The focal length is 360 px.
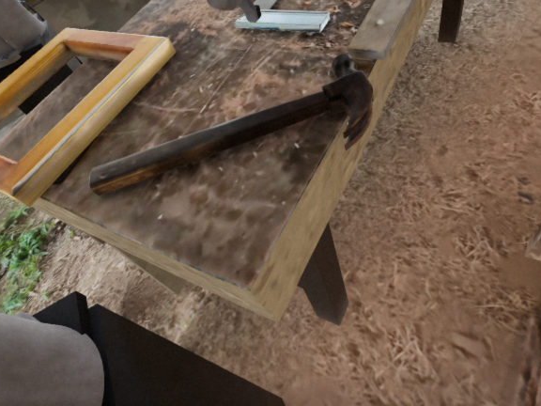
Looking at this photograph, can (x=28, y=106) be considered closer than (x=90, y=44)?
No

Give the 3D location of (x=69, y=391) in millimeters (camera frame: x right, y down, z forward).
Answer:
(-149, 140, 271)

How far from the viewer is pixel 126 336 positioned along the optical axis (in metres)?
0.374

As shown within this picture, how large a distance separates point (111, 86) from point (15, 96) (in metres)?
0.223

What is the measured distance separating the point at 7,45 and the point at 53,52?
0.145m

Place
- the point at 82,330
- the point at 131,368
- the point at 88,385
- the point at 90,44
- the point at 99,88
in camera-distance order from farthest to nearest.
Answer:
the point at 90,44, the point at 99,88, the point at 131,368, the point at 82,330, the point at 88,385

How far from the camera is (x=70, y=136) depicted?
482mm

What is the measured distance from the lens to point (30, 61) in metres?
0.641

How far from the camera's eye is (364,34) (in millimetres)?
462

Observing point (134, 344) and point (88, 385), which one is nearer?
point (88, 385)

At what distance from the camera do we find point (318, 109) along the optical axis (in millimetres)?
405

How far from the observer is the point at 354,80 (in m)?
0.398

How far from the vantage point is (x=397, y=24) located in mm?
457

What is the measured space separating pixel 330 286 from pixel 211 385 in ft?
1.263

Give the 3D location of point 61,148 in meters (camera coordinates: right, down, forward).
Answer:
(-0.271, -0.072, 0.475)

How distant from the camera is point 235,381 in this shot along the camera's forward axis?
65.2cm

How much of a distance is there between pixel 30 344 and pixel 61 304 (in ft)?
0.285
